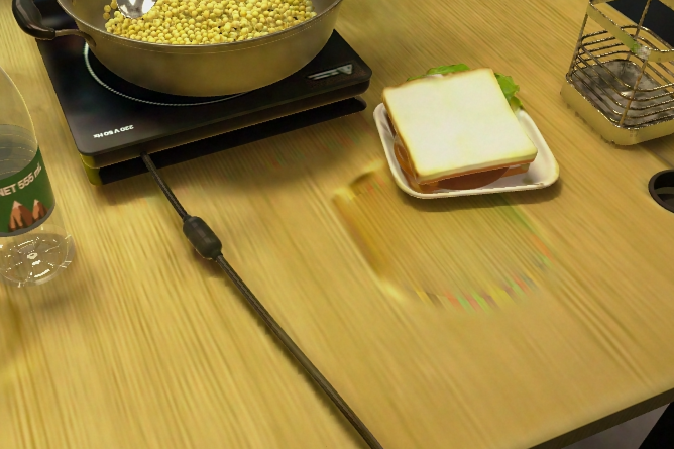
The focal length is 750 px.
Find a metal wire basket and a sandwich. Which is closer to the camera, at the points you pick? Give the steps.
Metal wire basket: at (624, 89), depth ≈ 74.6 cm
Sandwich: at (479, 145), depth ≈ 65.0 cm
Comparison: 65.0 < 74.6
Closer: sandwich
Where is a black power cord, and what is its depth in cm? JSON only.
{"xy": [212, 244], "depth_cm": 59.6}
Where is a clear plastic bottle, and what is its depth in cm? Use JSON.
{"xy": [3, 164], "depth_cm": 51.5}
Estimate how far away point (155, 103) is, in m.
0.682
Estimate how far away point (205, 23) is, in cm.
74.9
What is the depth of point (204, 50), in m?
0.600
